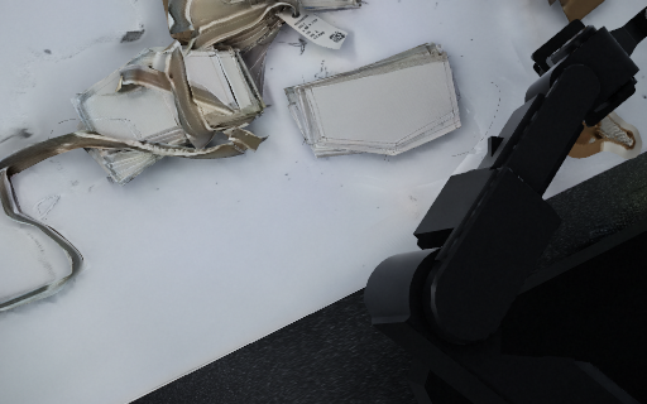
The camera's distance to the spot at column 629, row 198 comes out to 255 centimetres.
Of the spot at column 527, row 365 and the spot at column 116, row 150, the lower depth value goes to the spot at column 527, row 365.
Seen from the camera, the long looped strap at column 6, row 171 lies at a depth of 159 centimetres.
